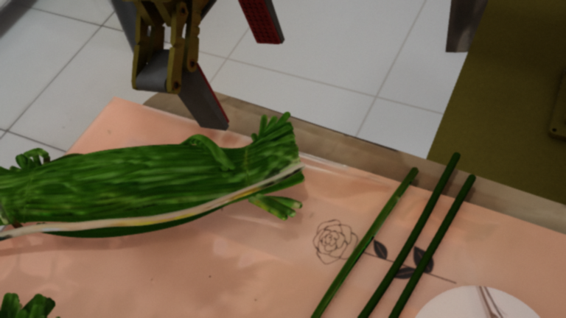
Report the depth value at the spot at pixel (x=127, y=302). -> ~56.0 cm
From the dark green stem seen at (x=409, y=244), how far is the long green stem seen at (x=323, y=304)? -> ~9.2 cm
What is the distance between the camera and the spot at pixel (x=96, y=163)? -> ~59.2 cm
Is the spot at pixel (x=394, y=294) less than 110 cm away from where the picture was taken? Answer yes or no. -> yes
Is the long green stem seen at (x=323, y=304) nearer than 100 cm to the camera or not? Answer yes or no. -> yes
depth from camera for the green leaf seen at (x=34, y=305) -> ~48.6 cm
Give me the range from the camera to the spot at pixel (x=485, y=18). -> ~116.4 cm
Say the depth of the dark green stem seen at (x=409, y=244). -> ~54.7 cm
